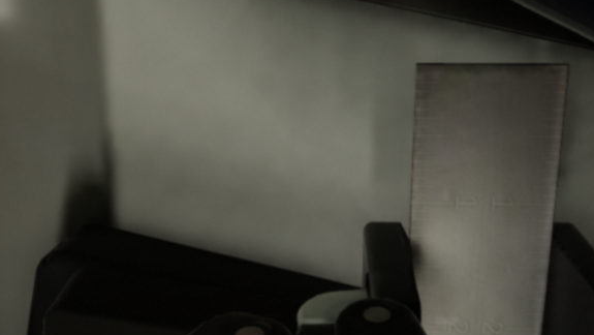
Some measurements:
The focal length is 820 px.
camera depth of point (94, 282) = 6.8 inches
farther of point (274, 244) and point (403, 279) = point (274, 244)
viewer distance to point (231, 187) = 7.7 inches
